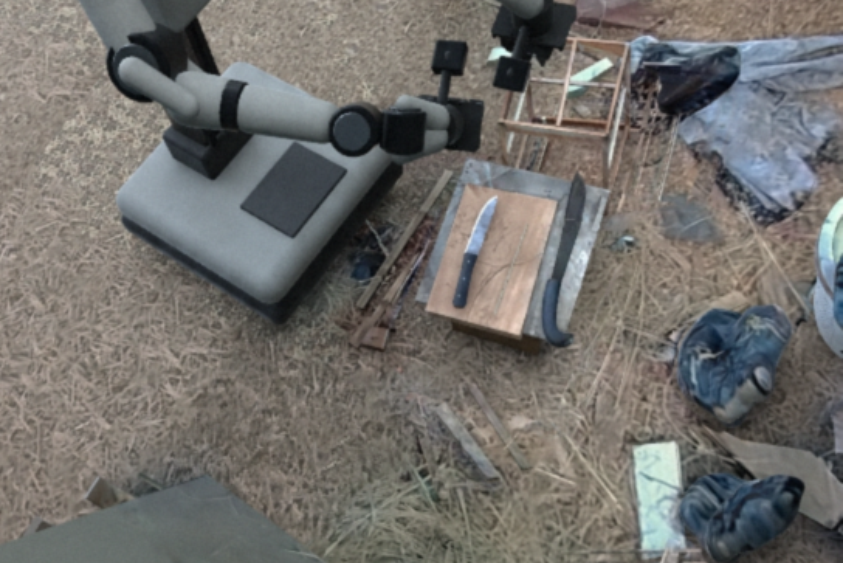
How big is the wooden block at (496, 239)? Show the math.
Actual span ≈ 29.3 cm
Edges: (472, 327), (510, 192)
Apparent span = √((510 − 472)² + (327 − 192)²) = 140 px
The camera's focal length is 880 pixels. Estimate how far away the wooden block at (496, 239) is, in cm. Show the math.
Distance from the camera = focal length × actual span / apparent span = 880 × 29.3 / 140 = 184.2 cm
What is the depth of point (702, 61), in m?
2.07
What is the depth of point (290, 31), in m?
2.37
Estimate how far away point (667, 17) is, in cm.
218.9
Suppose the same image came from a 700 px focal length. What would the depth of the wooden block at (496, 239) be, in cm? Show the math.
Distance from the camera = focal length × actual span / apparent span = 700 × 29.3 / 140 = 146.5 cm
